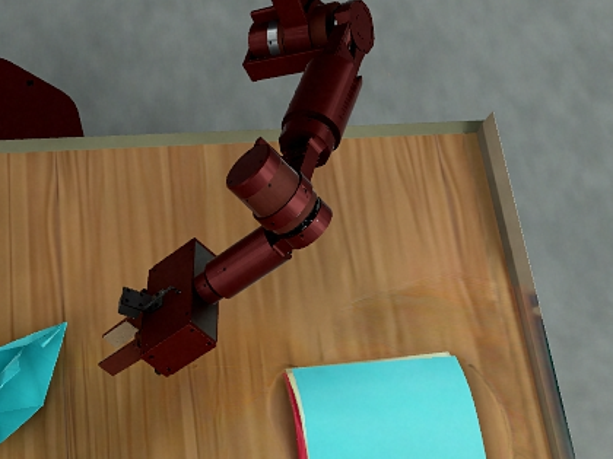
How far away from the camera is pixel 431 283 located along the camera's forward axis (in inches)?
60.05

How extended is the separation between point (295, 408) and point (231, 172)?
1.225ft

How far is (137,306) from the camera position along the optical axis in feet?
4.027

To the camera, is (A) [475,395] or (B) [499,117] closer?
(A) [475,395]

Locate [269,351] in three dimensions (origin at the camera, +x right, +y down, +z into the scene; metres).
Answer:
(-0.047, 0.156, 1.446)

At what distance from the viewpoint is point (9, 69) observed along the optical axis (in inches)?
81.32

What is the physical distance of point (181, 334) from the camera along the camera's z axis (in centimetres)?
117.3

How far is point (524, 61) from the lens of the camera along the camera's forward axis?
2.539 m

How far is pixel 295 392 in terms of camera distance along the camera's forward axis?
1.406 m

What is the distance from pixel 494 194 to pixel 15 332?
0.672m

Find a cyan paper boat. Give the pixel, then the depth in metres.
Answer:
(24,392), 1.368 metres

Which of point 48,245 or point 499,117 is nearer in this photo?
point 48,245

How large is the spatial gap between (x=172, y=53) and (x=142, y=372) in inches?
45.26

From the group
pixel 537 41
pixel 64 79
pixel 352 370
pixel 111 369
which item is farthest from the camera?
pixel 537 41

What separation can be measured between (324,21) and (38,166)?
457 mm

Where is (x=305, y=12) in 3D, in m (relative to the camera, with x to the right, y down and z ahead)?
(-0.001, -0.252, 1.323)

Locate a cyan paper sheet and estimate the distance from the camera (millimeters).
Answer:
(374,449), 1391 millimeters

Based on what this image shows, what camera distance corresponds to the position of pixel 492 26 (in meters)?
2.569

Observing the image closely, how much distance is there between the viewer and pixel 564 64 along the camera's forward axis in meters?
2.552
